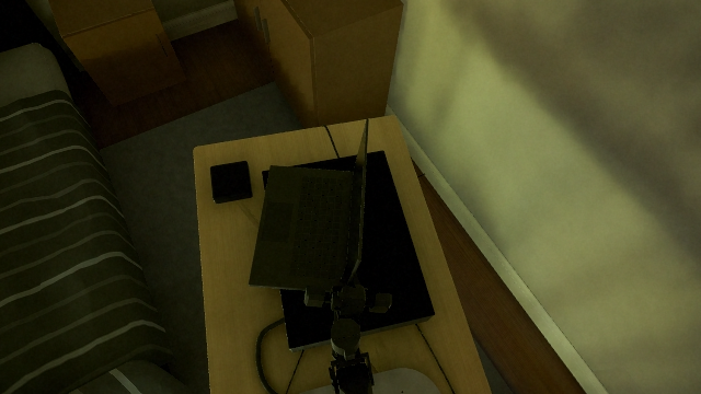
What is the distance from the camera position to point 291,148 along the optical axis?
1282 mm

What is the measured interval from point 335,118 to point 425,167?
561 mm

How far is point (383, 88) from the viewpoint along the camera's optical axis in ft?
7.107

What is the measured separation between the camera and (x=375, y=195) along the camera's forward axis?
3.675ft

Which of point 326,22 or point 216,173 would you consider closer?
point 216,173

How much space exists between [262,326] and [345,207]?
37.0 centimetres

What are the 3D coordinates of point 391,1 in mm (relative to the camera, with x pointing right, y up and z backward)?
(174, 829, -1739)

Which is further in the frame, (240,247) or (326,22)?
(326,22)

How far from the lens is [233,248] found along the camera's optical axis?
1.127 metres

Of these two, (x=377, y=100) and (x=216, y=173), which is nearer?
(x=216, y=173)

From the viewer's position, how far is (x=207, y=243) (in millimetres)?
1131

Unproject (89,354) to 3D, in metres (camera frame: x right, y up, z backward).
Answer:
(-0.929, -0.559, -1.458)

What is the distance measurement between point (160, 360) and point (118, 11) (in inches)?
65.93

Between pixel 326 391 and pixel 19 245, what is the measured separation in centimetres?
143.9

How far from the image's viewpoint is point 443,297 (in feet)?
3.583

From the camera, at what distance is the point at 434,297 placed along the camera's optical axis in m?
1.091

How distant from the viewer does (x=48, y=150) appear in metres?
1.817
